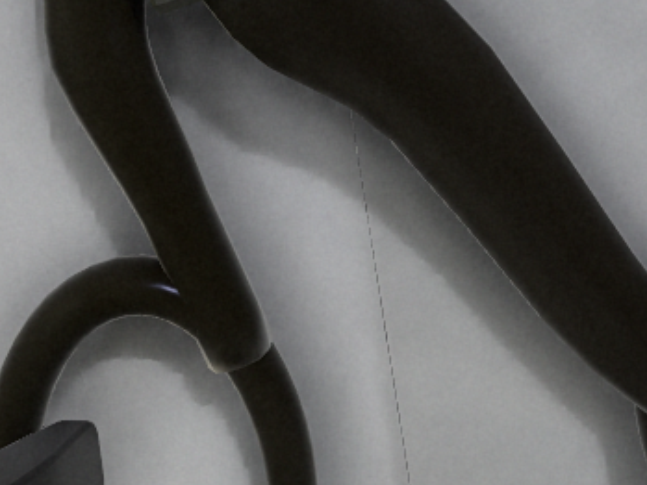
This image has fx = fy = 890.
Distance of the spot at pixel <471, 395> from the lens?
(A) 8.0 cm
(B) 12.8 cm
(B) 12.8 cm
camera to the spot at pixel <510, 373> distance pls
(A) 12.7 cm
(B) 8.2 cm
(A) 12.7 cm
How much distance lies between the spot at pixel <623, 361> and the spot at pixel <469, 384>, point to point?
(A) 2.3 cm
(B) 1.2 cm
(A) 2.3 cm
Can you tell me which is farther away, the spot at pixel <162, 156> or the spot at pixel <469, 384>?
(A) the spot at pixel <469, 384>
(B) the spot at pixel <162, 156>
(A) the spot at pixel <469, 384>
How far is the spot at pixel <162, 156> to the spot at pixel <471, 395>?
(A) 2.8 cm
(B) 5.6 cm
(B) 5.6 cm
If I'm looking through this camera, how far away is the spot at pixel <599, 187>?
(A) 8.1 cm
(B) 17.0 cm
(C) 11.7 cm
(C) 11.7 cm
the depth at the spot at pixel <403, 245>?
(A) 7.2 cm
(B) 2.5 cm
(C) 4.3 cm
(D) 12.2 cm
(D) 12.2 cm
